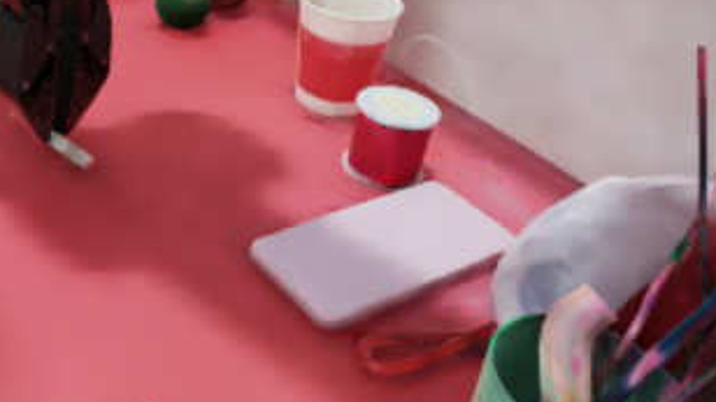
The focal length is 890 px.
* **deeper of the phone near (438, 242) and the surface at (147, 91):** The surface at (147, 91)
* **the paper cup near (352, 38) range from camera:** 58.7 centimetres
* **3D distance between the phone near (438, 242) and the paper cup near (352, 38):** 15.3 centimetres
* **depth to the surface at (266, 400):** 40.7 centimetres
* **measured depth of the surface at (421, 103):** 57.1 centimetres
* **the surface at (614, 161) distance from lens:** 60.4 centimetres
* **the surface at (533, 396) camera distance:** 37.4 centimetres
